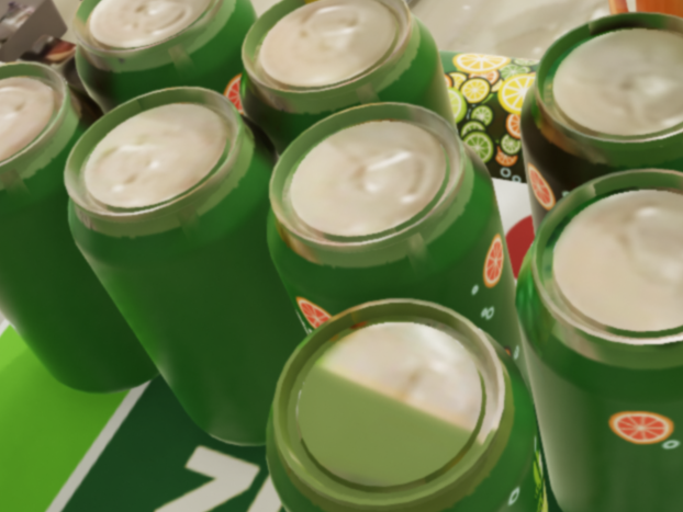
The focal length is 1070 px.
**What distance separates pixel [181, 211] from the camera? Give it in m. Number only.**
0.301

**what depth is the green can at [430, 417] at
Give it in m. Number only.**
0.245

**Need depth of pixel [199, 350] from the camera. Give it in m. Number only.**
0.335

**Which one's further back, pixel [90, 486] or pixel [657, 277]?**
pixel [90, 486]

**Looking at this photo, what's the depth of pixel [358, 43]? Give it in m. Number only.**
0.332

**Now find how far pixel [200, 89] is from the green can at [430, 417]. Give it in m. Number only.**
0.138

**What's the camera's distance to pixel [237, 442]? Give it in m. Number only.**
0.376

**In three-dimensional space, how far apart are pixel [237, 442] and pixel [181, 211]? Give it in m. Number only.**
0.108

